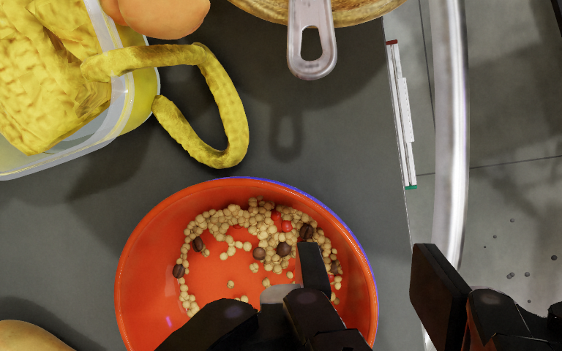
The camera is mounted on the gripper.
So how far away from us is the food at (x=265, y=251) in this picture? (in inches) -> ~11.3 inches.
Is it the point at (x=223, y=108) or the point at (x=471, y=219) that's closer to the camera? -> The point at (x=223, y=108).
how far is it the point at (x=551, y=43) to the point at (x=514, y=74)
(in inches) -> ~3.7 inches.
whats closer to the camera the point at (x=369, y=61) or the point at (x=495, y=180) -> The point at (x=369, y=61).
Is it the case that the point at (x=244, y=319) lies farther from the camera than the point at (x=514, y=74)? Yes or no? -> No.
